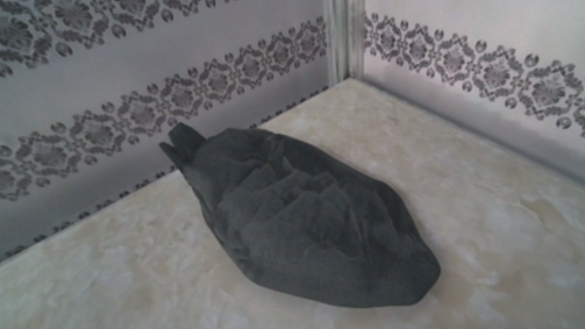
1. In this picture, how far from the camera is the spot at x=188, y=34?
0.396 m.
2. From the viewpoint of this shot, is the spot at x=43, y=130 under 0.8 m away?
Yes.
3. Can you tell me which is farther away, the spot at x=171, y=123 or the spot at x=405, y=254?
The spot at x=171, y=123.
4. The spot at x=171, y=123 is how far from the spot at x=568, y=41?
0.502 m.
